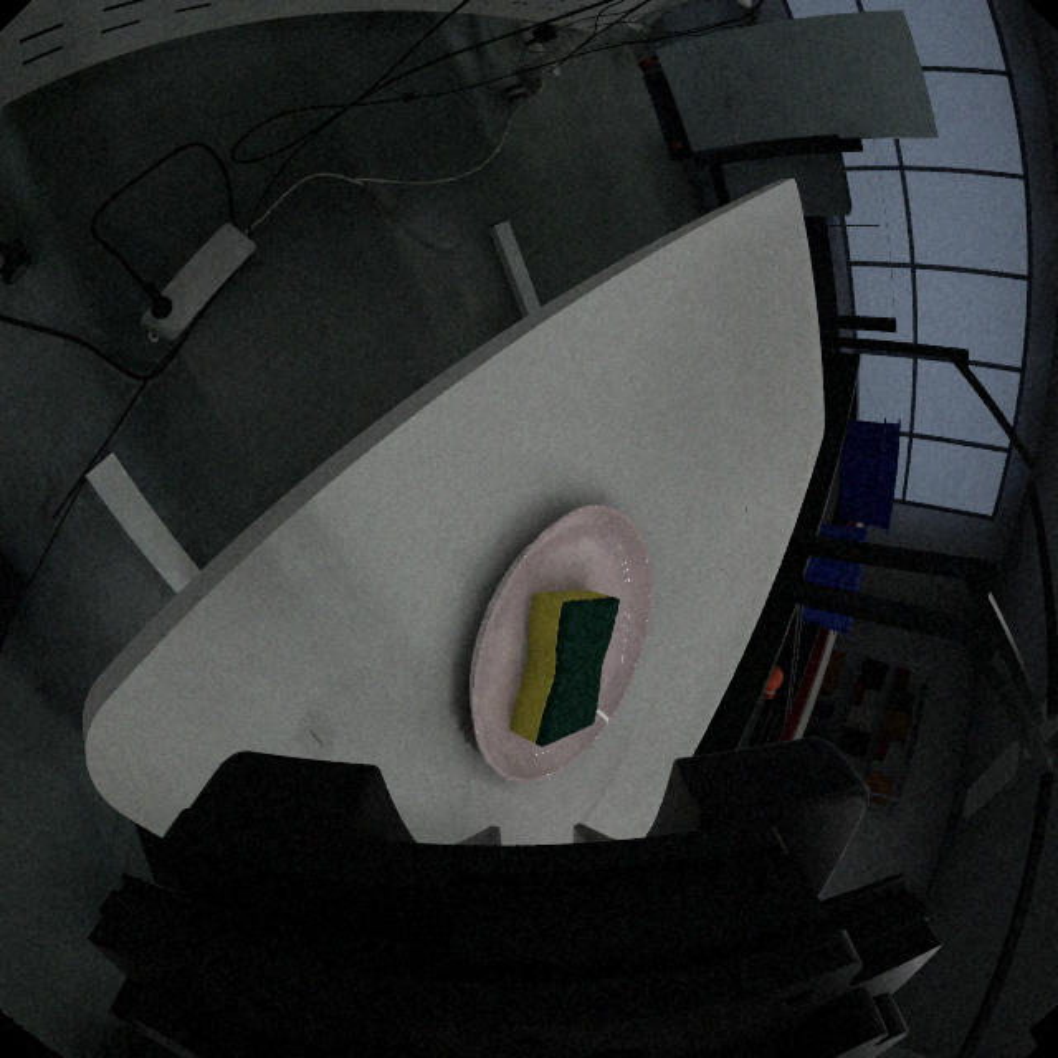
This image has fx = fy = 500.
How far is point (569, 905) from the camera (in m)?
0.031
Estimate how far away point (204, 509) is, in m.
0.767
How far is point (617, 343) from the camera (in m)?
0.315
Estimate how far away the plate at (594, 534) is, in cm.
31.3
